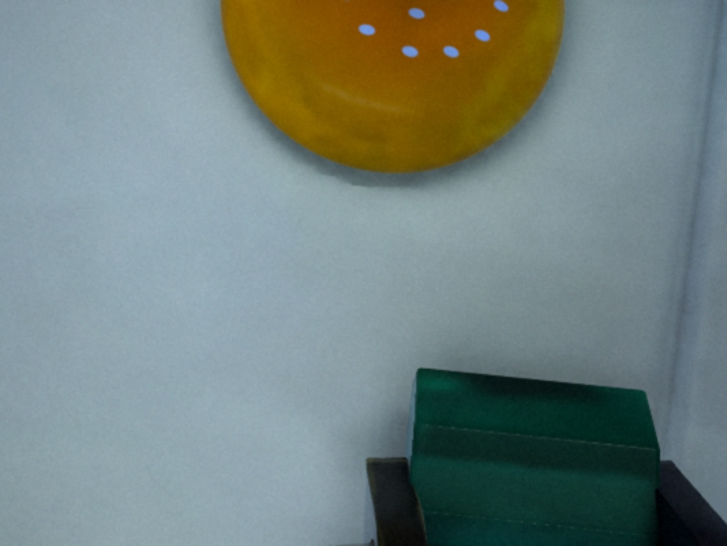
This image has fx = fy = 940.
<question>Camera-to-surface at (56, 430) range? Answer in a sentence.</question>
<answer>The surface at (56, 430) has a depth from the camera of 18.4 cm.</answer>
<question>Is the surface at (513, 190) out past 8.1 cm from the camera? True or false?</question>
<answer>true</answer>
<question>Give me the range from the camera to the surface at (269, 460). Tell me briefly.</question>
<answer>The surface at (269, 460) sits 18.7 cm from the camera.</answer>
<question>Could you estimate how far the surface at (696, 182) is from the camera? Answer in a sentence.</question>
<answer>The distance between the lens and the surface at (696, 182) is 19.9 cm.</answer>
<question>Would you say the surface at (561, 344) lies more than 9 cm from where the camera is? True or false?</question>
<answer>true</answer>
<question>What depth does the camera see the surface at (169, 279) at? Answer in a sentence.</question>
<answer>The estimated depth of the surface at (169, 279) from the camera is 18.9 cm.</answer>
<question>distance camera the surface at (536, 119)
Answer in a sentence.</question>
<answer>From the lens, the surface at (536, 119) is about 19.8 cm away.</answer>
